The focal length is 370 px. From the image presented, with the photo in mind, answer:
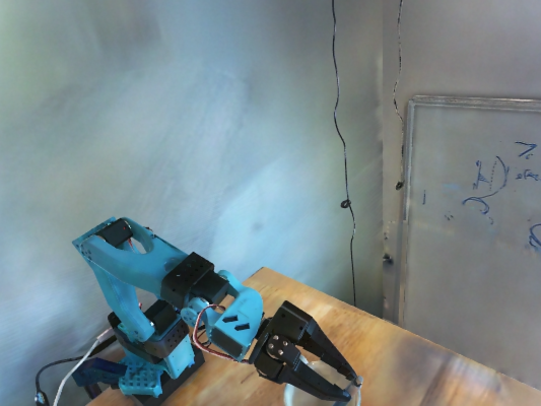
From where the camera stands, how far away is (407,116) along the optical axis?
3.597 ft

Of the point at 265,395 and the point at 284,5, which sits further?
the point at 284,5

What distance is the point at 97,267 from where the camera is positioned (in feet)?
1.382

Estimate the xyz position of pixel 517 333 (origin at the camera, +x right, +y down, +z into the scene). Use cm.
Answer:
(79.0, 41.8, 113.6)

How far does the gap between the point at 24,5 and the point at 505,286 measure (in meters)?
1.310

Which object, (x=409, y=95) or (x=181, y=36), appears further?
(x=409, y=95)

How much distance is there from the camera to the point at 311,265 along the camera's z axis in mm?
1068

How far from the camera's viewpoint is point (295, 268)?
101.5 centimetres

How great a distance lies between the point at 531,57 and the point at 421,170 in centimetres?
40.6

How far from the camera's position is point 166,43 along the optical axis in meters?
0.602

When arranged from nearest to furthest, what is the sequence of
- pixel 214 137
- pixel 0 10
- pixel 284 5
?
1. pixel 0 10
2. pixel 214 137
3. pixel 284 5

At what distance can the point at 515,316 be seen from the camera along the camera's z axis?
1.118m

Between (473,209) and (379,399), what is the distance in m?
0.808

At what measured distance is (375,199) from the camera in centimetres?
127.7

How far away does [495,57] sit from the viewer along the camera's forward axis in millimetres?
901

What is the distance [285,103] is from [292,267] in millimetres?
439

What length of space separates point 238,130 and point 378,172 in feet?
2.172

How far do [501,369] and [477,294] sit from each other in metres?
0.300

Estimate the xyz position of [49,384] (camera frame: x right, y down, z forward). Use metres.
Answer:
(-0.343, 0.282, 0.587)

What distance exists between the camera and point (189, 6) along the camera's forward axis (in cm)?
61.5

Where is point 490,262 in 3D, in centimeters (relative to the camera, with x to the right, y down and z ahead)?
(68.3, 18.4, 110.3)

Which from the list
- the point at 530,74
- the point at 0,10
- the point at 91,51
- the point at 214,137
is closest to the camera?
the point at 0,10

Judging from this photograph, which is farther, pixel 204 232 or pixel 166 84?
pixel 204 232
